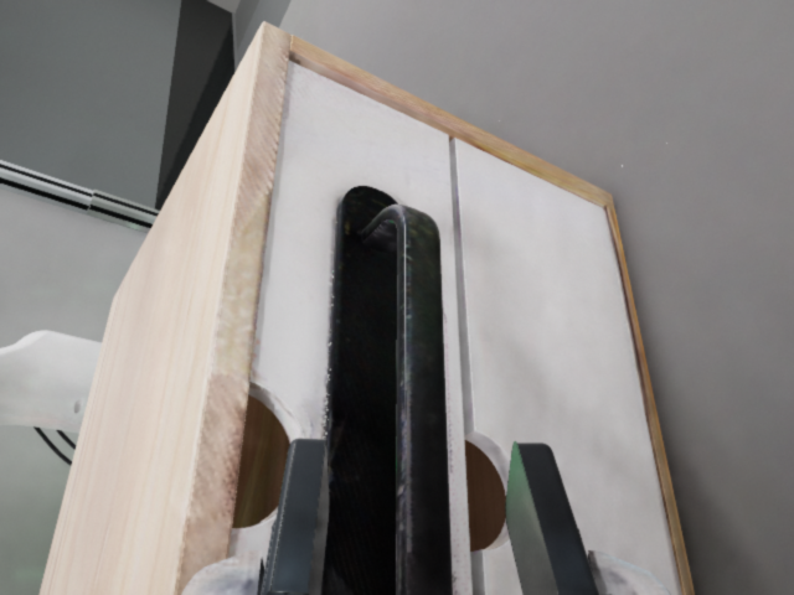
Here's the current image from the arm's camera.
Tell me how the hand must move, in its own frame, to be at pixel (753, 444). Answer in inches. Right by 5.2 inches, down by 2.9 inches, forward by 3.8 inches
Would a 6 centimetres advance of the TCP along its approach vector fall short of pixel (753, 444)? Yes
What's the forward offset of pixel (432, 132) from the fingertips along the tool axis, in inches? About 7.6 inches
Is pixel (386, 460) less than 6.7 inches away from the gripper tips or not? Yes
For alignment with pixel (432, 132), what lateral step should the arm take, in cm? Right by 1.0 centimetres
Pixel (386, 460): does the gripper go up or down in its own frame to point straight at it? Down
